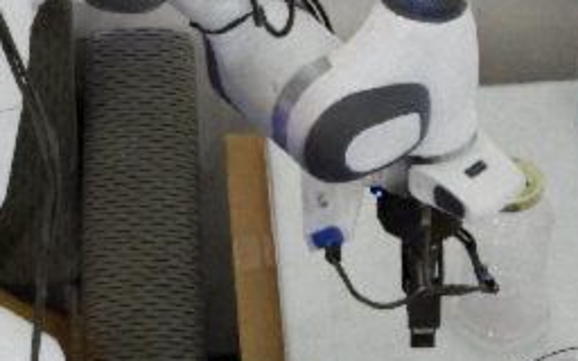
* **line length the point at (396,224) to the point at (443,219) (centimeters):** 4
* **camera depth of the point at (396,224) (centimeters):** 250
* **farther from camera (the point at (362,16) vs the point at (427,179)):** point at (362,16)
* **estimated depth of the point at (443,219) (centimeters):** 249
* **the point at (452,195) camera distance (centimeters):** 243
